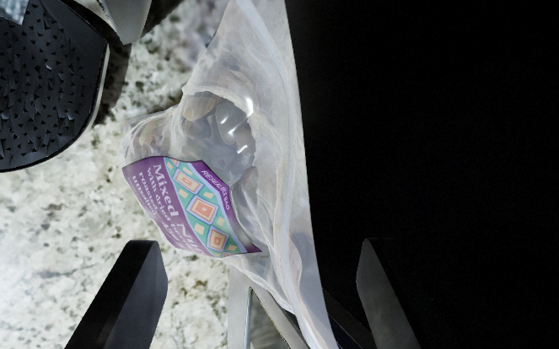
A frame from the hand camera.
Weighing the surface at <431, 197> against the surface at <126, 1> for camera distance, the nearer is the surface at <431, 197>.
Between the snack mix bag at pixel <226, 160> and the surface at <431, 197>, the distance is 0.08 meters.
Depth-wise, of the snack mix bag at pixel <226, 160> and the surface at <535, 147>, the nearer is the surface at <535, 147>.
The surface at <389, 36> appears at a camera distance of 0.12 meters.
